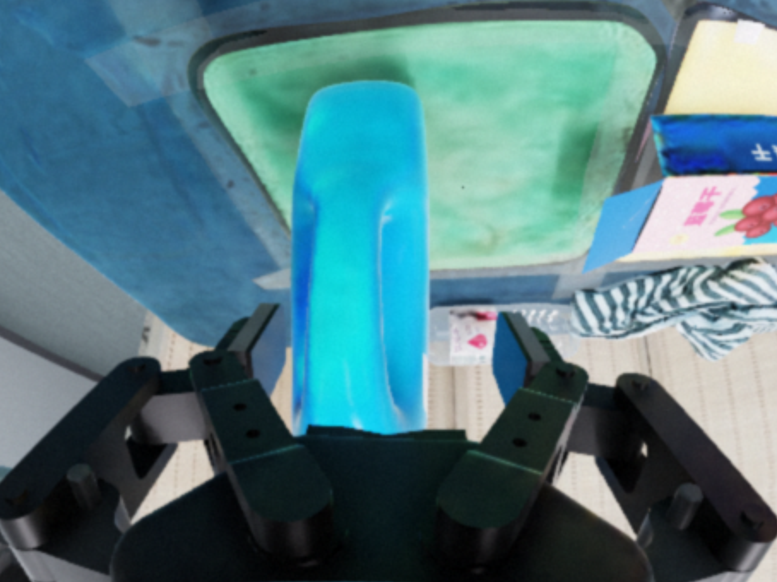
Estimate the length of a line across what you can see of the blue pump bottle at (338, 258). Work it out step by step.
Real span ≈ 6.8 cm
Edge pixels: (290, 258), (429, 258)
Span in pixels = 429 - 290 = 139 px
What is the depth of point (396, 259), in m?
0.226
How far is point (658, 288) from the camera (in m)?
0.500
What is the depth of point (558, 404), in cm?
8.9
